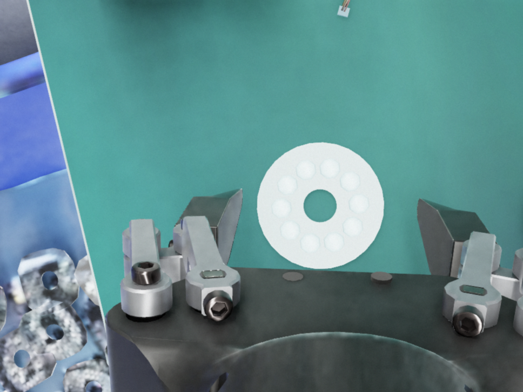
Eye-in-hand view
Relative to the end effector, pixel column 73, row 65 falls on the left.
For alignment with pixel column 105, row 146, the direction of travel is left.
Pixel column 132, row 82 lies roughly 12 cm from the fingertips.
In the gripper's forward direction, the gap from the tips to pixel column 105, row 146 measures 6 cm.
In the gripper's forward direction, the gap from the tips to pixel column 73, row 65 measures 7 cm.
